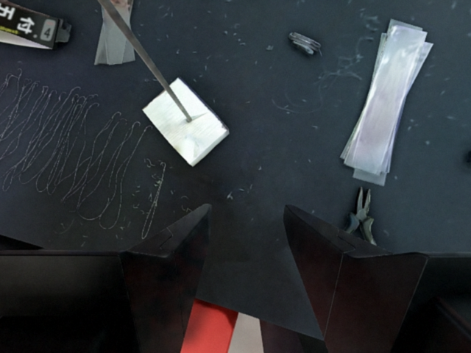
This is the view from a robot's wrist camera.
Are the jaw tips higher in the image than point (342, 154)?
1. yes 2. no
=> 2
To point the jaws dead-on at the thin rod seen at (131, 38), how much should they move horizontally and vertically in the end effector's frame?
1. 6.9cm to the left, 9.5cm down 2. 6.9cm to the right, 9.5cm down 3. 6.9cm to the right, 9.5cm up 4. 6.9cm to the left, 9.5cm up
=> 4
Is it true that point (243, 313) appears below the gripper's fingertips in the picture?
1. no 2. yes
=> 2
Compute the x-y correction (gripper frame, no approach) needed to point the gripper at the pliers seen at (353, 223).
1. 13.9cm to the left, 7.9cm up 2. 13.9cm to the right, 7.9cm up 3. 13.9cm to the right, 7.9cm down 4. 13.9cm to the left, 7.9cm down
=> 3
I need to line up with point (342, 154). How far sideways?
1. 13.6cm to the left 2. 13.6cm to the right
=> 2
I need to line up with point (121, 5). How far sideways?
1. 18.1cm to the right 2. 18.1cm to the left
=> 2
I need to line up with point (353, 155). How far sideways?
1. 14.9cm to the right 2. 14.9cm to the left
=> 1
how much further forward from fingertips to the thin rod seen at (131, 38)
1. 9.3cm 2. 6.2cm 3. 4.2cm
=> 3
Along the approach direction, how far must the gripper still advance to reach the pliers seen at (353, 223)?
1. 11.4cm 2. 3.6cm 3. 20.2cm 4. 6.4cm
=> 1
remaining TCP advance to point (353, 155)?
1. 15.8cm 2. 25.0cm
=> 1
